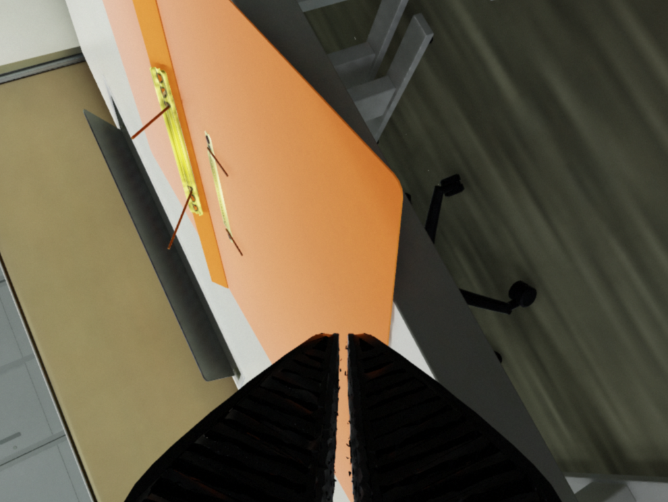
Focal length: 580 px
Q1. What's the extra depth of the black office chair seen at [520, 296] beyond the grey cable grommet lid seen at [204, 299]?
A1. approximately 59.1 centimetres

Q2. What's the extra depth of the yellow metal fastener strip seen at [179, 158] beyond the surface at [321, 340]?
A2. approximately 33.4 centimetres

Q3. What's the extra depth of the surface at [271, 230] beyond the surface at [328, 235]?
A3. approximately 8.5 centimetres

Q4. What's the extra depth of the surface at [248, 273] beyond the surface at [354, 375]?
A4. approximately 33.6 centimetres

Q5. Distance between the black office chair seen at [520, 296] and the yellow metal fastener strip seen at [179, 158] please
A5. approximately 125.0 centimetres

Q6. The surface at [285, 385] is how far from the camera?
A6. approximately 10.2 centimetres

Q7. What's the distance from my viewpoint to the surface at [323, 335]?
A7. approximately 11.6 centimetres

